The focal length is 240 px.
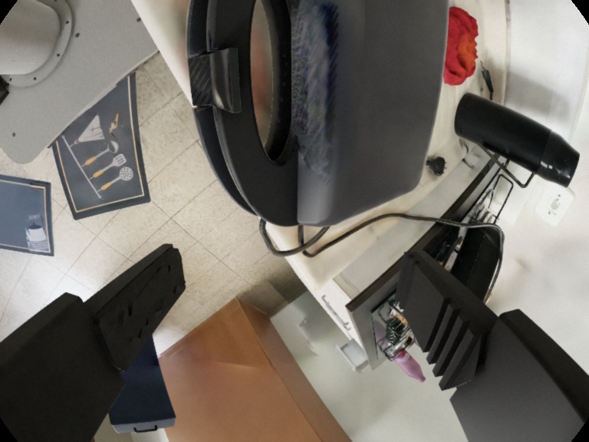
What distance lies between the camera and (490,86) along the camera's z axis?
1.017 ft

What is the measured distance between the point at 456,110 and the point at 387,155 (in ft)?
1.016

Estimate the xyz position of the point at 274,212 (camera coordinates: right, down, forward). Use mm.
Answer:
(-14, -6, 169)

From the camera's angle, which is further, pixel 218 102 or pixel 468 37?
pixel 468 37

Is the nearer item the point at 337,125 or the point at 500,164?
the point at 337,125

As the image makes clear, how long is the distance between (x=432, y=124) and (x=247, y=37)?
0.161 meters

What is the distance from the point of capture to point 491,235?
1.085 ft

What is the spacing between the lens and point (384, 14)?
0.096 m

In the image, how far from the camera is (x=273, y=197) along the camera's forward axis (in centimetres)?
16.1

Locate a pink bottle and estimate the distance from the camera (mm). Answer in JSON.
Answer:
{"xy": [402, 357], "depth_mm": 835}

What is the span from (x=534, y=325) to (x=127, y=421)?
138.6cm

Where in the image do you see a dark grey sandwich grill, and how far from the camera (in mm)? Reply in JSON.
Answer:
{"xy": [324, 150], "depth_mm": 142}

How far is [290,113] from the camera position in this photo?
5.92 inches

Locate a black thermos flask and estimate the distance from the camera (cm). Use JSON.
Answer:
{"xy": [496, 130], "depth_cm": 27.8}

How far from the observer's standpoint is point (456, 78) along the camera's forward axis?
26.0cm

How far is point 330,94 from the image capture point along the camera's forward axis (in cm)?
12.0

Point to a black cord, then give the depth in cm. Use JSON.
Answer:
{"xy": [281, 254], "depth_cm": 24.0}

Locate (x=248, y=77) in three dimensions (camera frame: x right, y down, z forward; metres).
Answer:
(-0.024, -0.073, 0.108)

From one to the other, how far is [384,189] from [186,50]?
0.549 feet

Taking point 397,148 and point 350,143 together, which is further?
point 397,148

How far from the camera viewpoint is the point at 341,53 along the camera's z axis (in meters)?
0.104
